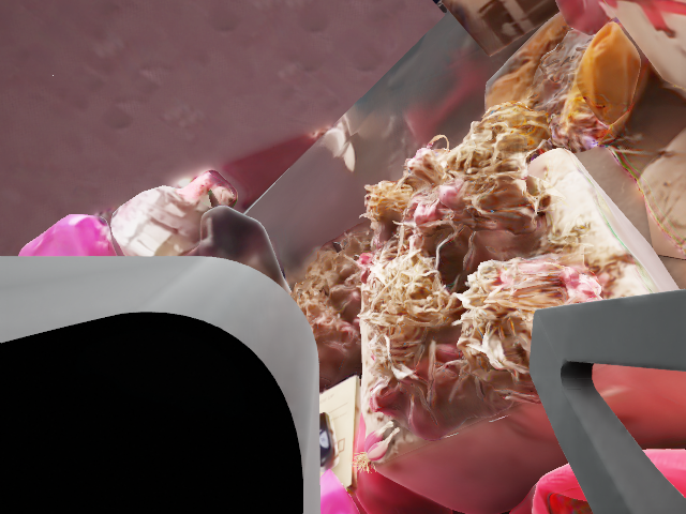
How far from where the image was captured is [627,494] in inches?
2.86

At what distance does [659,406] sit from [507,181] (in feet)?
1.032

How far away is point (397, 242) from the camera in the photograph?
0.763 metres

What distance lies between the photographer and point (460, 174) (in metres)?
0.629

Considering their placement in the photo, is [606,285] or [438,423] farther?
[438,423]

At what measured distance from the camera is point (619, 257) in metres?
0.574

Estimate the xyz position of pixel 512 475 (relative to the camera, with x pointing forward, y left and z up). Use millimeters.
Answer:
(704, -241, -311)

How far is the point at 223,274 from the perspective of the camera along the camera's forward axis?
23mm

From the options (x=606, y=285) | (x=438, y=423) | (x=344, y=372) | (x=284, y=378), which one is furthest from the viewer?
(x=344, y=372)

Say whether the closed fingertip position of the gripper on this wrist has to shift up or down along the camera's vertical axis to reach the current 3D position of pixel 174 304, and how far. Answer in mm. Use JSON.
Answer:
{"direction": "up", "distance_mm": 16}

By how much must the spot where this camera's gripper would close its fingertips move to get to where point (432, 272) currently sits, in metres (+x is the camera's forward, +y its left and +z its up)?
(0.510, -0.116, -0.002)

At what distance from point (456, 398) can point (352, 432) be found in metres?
0.410

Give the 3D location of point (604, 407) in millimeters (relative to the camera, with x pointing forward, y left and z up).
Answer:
(86, -45, -26)

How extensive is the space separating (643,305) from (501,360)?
0.482 metres

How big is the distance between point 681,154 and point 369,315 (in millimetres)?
723

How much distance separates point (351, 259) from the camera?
1.286m

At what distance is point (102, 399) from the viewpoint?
0.027m

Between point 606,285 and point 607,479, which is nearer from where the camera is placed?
point 607,479

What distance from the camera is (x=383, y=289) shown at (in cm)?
64.4

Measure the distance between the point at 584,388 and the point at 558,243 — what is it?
612 millimetres

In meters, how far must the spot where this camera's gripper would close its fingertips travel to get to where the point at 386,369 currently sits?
0.579

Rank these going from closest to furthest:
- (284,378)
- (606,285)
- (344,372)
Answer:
(284,378) → (606,285) → (344,372)

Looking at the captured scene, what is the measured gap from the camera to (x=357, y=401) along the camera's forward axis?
3.349 ft

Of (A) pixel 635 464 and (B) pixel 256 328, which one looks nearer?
(B) pixel 256 328

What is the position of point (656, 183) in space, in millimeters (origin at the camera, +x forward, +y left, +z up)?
(944, -596, 140)

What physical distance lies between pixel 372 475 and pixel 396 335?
32.2 centimetres

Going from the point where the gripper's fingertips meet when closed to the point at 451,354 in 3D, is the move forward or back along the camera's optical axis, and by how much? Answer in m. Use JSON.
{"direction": "forward", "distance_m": 0.512}
